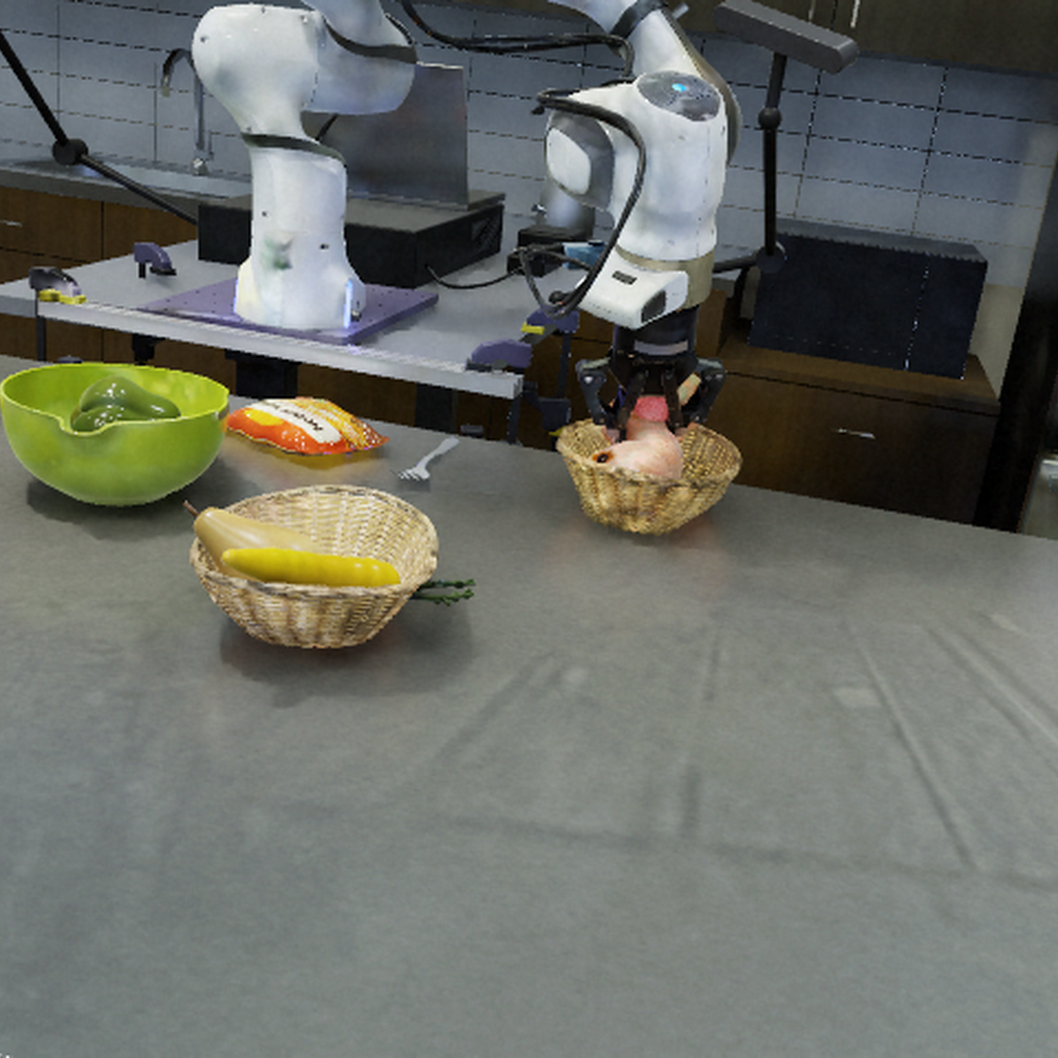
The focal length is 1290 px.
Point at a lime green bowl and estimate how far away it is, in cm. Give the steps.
Pixel: (34, 435)
Opposite edges: (7, 434), (224, 434)
Apparent size = 224 - 7 = 217 px
Actual size ≈ 16.9 cm
Depth = focal length × actual size / apparent size = 1290 × 16.9 / 217 = 100.5 cm
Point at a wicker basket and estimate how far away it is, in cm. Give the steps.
Pixel: (618, 492)
Opposite edges: (571, 474), (729, 483)
Apparent size = √((729 - 571)² + (483 - 474)²) = 158 px
Actual size ≈ 14.5 cm
Depth = focal length × actual size / apparent size = 1290 × 14.5 / 158 = 118.4 cm
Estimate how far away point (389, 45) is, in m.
1.478
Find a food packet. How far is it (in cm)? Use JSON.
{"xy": [333, 430], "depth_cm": 128.4}
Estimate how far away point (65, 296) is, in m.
1.577
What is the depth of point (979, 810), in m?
0.785
